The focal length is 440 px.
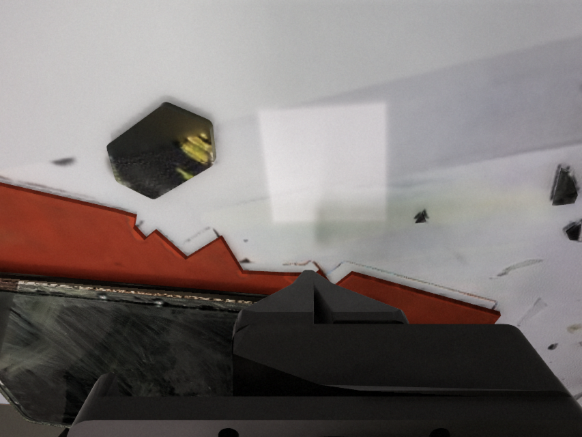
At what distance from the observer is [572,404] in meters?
0.087

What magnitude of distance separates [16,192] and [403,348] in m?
0.187

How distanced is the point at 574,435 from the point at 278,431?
0.056 m

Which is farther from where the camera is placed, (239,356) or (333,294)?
(333,294)

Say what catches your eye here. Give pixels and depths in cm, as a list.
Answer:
- black shard [568, 189]: 16.0 cm

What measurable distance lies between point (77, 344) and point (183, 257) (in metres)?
0.105

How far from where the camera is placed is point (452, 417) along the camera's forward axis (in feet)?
0.273

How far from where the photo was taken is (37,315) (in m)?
0.248

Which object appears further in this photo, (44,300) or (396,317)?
(44,300)

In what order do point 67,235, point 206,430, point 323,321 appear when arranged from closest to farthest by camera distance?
point 206,430
point 323,321
point 67,235

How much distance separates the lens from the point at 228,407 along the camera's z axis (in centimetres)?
8.5

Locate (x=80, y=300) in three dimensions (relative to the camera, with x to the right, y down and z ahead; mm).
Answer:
(-111, 43, 233)

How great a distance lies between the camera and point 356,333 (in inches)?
4.15

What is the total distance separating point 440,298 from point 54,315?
8.07 inches

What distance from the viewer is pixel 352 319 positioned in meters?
0.109

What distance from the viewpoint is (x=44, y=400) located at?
1.046 ft

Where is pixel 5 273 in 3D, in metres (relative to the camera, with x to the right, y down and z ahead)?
(-0.153, 0.029, 0.236)

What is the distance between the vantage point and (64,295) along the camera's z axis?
0.234 metres
